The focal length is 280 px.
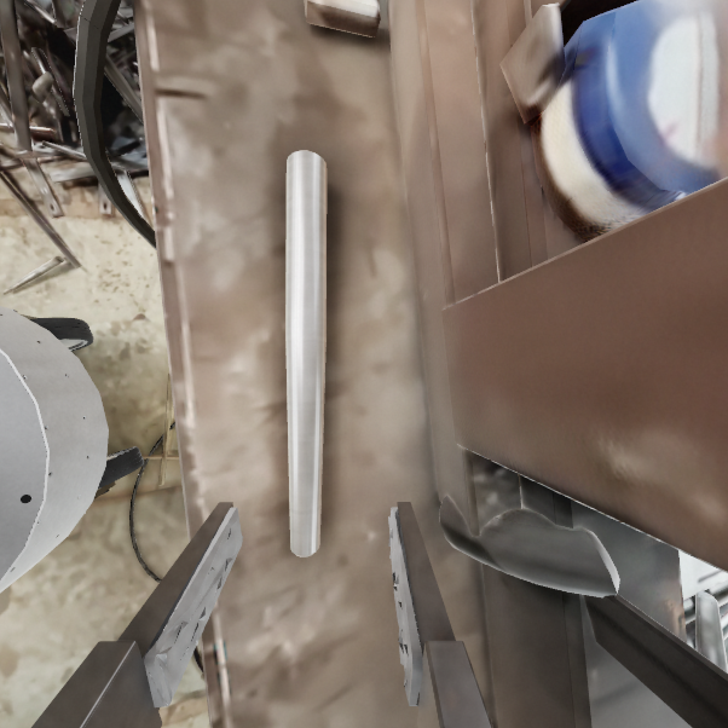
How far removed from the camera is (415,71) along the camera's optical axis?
10.3cm

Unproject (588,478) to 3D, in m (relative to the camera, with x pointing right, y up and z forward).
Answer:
(0.042, -0.021, 0.054)

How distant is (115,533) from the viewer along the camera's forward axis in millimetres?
699

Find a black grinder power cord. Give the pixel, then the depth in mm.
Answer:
(94, 22), 96 mm

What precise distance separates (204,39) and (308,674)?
256 mm

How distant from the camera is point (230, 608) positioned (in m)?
0.109

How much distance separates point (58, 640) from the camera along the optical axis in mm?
666

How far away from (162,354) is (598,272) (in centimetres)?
88.6

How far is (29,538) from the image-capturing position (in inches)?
15.37

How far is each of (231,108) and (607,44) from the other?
0.395 feet

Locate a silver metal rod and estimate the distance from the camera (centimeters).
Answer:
(307, 542), 10.4 centimeters

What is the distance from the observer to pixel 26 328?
0.461 m

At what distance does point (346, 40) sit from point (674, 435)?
0.593 ft

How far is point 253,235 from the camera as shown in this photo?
11.2 centimetres

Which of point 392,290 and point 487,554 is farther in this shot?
point 392,290

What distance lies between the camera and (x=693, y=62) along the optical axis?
0.218ft

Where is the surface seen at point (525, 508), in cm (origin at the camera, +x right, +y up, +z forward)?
(5.8, -5.2, 10.3)

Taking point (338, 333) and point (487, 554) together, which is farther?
point (338, 333)

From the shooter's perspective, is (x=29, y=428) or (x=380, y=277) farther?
(x=29, y=428)
